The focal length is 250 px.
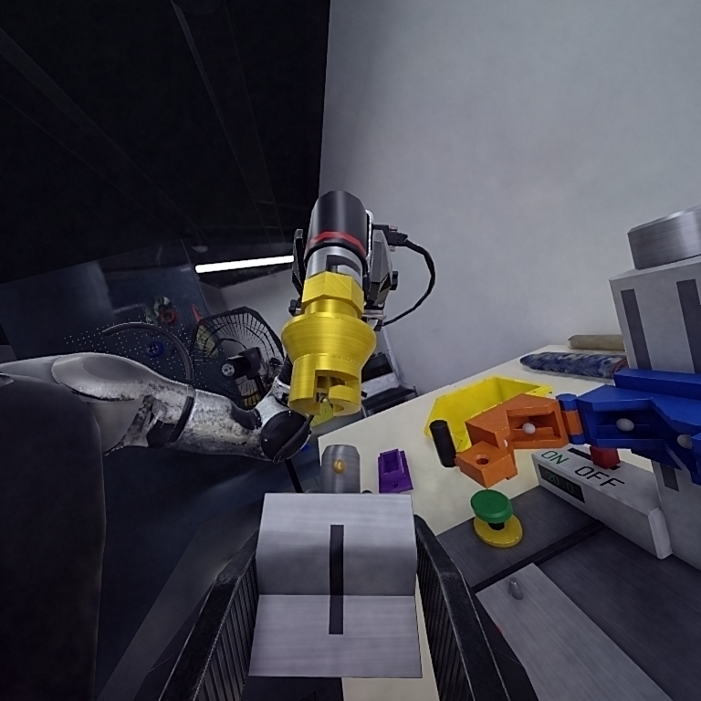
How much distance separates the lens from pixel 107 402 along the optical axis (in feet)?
0.650

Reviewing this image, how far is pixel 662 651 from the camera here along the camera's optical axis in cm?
14.5

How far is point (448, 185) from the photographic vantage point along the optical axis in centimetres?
102.5

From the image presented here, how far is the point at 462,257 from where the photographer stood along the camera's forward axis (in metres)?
1.090

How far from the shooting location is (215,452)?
0.909 feet

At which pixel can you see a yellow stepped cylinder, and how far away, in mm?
(330, 302), 112 mm

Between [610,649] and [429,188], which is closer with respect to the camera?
[610,649]

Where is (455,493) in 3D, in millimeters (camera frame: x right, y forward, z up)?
(144, 341, -195)

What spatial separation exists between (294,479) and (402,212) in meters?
1.671

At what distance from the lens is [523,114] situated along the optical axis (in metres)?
0.677

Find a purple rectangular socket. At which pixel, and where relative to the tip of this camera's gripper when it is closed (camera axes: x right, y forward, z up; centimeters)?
(389,465), offset (7.3, 35.3, -13.9)

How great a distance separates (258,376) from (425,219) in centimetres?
120.2

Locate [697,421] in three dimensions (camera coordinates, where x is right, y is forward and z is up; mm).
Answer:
(170, 122, -35)

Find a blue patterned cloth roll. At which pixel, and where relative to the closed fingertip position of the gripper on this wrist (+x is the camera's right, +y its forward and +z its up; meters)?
[608,362], offset (0.501, 0.387, 0.043)

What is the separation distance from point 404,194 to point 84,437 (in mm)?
1569

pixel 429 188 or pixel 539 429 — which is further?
pixel 429 188

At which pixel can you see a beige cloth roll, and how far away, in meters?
[603,340], 0.612 meters

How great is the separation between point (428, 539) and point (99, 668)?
1.891m

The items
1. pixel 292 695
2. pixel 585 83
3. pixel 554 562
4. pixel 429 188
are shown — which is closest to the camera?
pixel 554 562

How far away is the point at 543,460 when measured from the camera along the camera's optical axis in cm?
26.4

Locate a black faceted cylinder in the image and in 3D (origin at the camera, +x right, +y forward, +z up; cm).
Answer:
(331, 214), at (-1.0, 13.4, 7.3)

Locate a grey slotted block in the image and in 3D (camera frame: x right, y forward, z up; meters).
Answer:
[350,539], at (0.000, 0.072, -0.055)

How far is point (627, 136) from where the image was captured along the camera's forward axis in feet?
1.677
